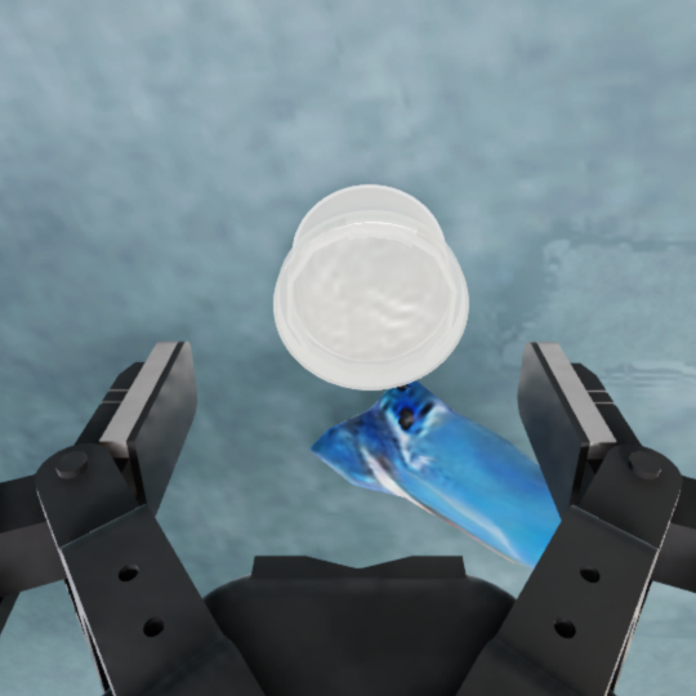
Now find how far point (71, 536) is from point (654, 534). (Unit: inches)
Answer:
3.5 in
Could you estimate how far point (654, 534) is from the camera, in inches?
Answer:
3.6 in
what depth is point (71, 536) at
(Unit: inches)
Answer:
3.6 in
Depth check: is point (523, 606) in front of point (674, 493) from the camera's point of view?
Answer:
Yes
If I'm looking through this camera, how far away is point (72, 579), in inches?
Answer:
3.2 in
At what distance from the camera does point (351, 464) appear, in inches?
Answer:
9.7 in
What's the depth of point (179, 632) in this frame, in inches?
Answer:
2.9 in
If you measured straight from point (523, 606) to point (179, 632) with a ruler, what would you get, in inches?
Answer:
1.7 in
